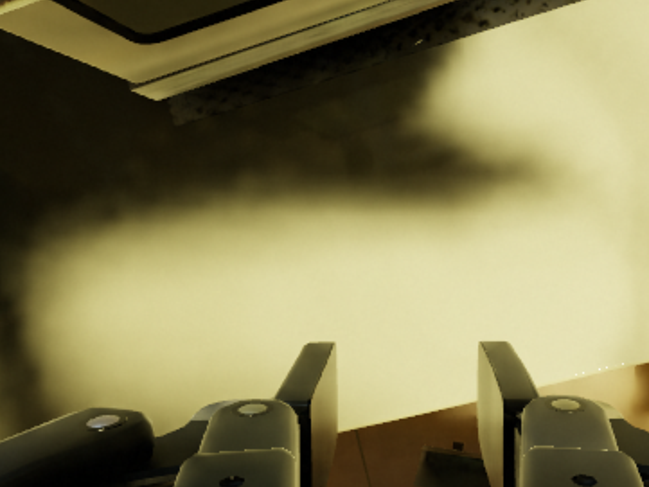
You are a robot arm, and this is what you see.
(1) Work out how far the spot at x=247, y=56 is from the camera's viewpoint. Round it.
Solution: Its depth is about 13in.
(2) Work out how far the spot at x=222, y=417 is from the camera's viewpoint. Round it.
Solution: Its depth is about 4in.
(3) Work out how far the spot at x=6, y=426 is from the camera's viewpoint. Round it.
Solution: Its depth is about 16in.
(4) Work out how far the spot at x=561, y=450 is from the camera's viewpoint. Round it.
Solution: Its depth is about 3in.
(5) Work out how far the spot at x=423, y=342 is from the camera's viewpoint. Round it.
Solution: Its depth is about 14in.
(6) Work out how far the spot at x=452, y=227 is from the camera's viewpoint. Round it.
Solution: Its depth is about 14in.
